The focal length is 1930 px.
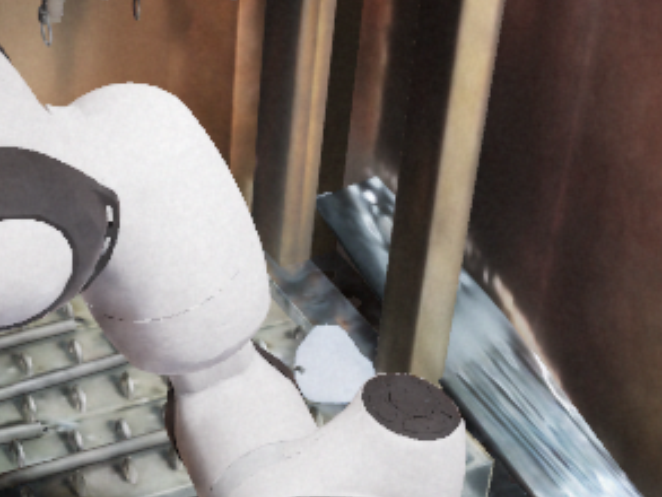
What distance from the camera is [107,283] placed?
3.547 ft

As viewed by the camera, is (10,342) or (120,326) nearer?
(120,326)

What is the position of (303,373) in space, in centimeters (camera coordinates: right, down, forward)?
(-2.4, 11.2, 173.1)

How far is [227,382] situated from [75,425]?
373 mm

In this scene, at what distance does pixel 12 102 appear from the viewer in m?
1.002

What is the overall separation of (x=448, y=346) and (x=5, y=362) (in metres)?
0.398

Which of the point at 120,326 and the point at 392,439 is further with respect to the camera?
the point at 392,439

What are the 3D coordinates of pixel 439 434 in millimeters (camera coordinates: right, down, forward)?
(72, 123, 1279)

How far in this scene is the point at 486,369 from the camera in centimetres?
171.7

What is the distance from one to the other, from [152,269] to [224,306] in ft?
0.187

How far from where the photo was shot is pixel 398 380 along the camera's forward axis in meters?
1.309

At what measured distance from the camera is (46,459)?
1.627 meters

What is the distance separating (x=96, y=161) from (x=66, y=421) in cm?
67.5

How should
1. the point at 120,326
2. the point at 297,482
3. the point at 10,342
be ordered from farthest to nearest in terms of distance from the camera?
1. the point at 10,342
2. the point at 297,482
3. the point at 120,326

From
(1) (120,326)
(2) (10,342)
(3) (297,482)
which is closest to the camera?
(1) (120,326)

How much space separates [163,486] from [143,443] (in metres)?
0.049

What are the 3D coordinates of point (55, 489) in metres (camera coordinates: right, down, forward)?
(-0.229, 0.200, 1.597)

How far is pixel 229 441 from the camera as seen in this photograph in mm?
1304

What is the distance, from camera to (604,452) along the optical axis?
64.50 inches

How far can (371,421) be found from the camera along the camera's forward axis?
127.5 cm

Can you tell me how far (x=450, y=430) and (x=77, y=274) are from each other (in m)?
0.382

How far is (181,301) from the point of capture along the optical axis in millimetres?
1089
